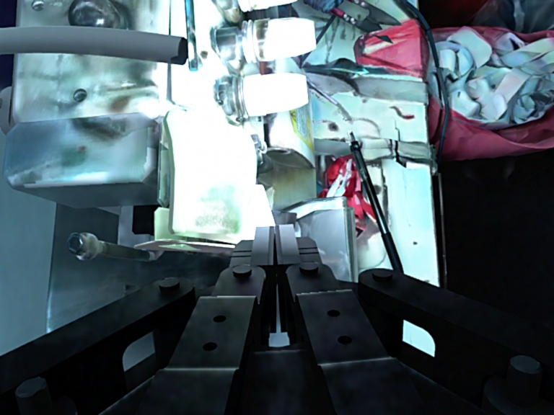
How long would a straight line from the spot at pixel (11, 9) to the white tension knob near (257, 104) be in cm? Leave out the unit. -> 31.9
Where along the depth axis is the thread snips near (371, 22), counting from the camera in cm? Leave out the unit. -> 41.6
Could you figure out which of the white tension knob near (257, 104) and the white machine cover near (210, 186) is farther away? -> white tension knob
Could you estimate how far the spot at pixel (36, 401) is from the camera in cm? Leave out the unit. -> 7.4
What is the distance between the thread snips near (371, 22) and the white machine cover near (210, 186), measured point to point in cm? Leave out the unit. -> 30.9
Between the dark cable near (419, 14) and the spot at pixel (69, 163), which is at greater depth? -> dark cable near (419, 14)
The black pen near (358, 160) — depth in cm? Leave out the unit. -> 38.9
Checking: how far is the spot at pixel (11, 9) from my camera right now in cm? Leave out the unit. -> 39.5
